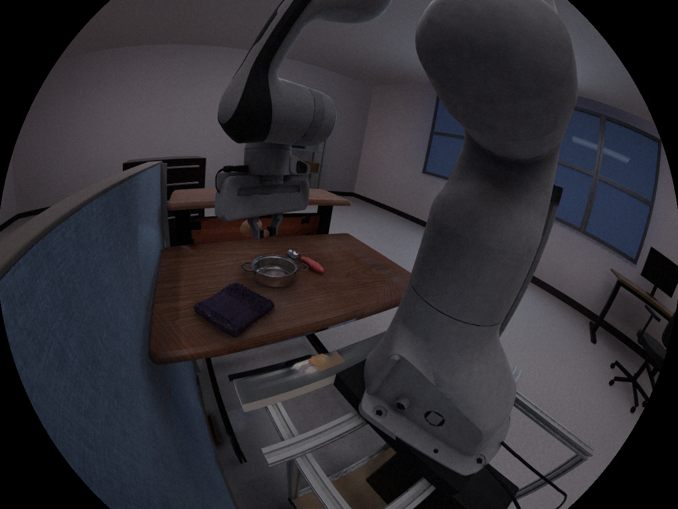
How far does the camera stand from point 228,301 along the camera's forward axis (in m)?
0.374

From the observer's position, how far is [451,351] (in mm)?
175

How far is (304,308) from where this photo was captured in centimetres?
42.6

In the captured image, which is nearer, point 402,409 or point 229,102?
point 402,409

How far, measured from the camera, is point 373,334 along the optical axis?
1304 millimetres

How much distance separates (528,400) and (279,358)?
3.314ft

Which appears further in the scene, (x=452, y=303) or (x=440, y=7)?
(x=452, y=303)

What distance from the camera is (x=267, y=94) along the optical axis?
8.68 inches

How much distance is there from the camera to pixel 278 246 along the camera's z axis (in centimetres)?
66.0

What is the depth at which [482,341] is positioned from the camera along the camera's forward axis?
170 mm

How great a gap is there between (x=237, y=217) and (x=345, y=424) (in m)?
0.343

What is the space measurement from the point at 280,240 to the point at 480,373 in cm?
63.3

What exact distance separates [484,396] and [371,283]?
40.8 cm

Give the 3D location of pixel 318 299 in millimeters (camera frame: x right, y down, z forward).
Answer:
(-42, 90, 461)

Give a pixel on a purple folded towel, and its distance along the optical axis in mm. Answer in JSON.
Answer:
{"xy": [239, 306], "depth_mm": 369}

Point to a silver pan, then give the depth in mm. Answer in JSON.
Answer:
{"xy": [262, 267], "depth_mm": 527}

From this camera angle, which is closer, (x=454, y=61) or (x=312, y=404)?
(x=454, y=61)

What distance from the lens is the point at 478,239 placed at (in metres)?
0.148

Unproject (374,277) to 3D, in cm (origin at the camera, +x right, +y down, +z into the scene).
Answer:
(8.9, 5.7, 59.1)
